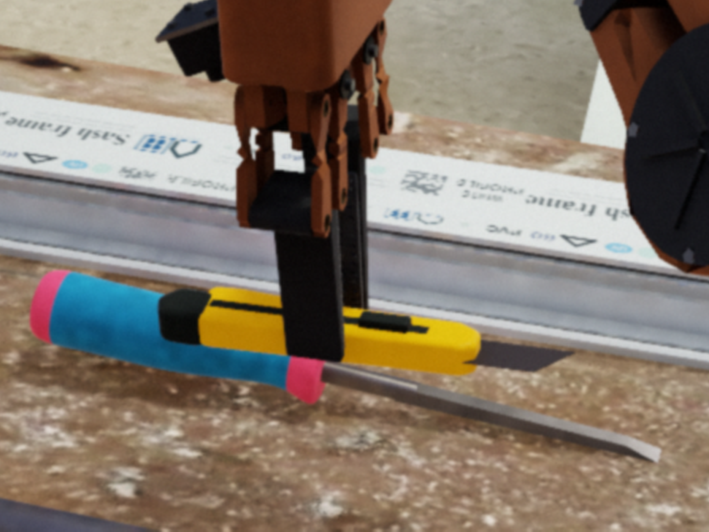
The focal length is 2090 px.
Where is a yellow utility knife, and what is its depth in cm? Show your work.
Location: (444, 358)
Edges: (452, 374), (459, 322)
Apparent size = √((459 − 452)² + (374 − 322)²) = 52 px
Real size ≈ 2.0 cm
Distance = focal length × real size / apparent size = 2090 × 2.0 / 52 = 80.4 cm
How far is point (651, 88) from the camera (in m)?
0.481
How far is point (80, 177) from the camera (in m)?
0.949
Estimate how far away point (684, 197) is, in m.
0.465
